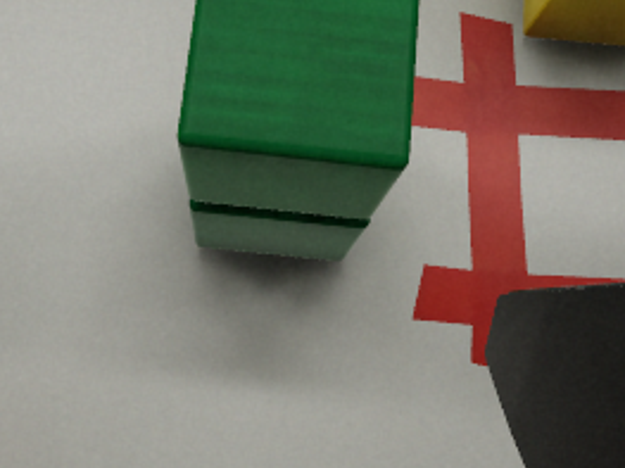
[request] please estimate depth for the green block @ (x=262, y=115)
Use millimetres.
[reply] ~173 mm
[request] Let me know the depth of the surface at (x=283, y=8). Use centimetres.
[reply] ~17.9 cm
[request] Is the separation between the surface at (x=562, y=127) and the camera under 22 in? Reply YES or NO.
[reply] YES
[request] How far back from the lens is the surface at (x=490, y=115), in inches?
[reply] ~11.3 in
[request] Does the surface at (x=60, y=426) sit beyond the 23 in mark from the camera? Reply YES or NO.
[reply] NO
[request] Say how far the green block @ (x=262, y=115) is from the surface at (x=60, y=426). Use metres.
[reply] ~0.134 m
